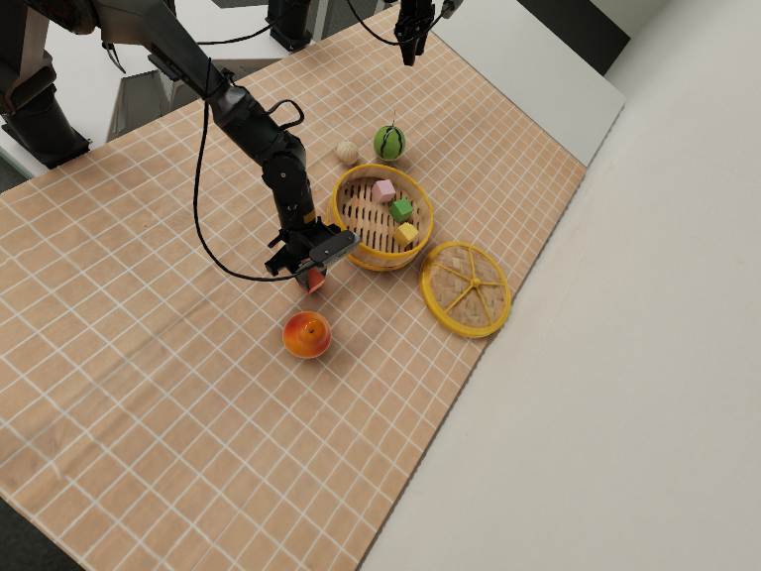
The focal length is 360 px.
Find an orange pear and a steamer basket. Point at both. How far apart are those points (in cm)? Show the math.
Orange pear: at (301, 328), depth ≈ 56.6 cm
Steamer basket: at (366, 252), depth ≈ 68.9 cm
Gap in the image plane ≈ 16.3 cm
Depth gap = 68.9 − 56.6 = 12.3 cm
Straight-line distance = √(gap in the image plane² + depth gap²) = √(16.3² + 12.3²) = 20.4 cm
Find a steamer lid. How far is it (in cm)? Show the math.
Position in the image: (457, 296)
Opposite edges: (428, 253), (501, 326)
Span in pixels = √((501 − 428)² + (326 − 253)²) = 103 px
True span ≈ 22.2 cm
Distance from the camera = focal length × true span / span in pixels = 360 × 22.2 / 103 = 77.6 cm
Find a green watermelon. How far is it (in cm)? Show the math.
Position in the image: (390, 139)
Opposite edges: (380, 128), (398, 157)
Span in pixels = √((398 − 380)² + (157 − 128)²) = 34 px
True span ≈ 7.4 cm
Distance from the camera = focal length × true span / span in pixels = 360 × 7.4 / 34 = 78.4 cm
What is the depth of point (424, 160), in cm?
91.7
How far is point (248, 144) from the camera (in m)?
0.447
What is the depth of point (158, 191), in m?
0.655
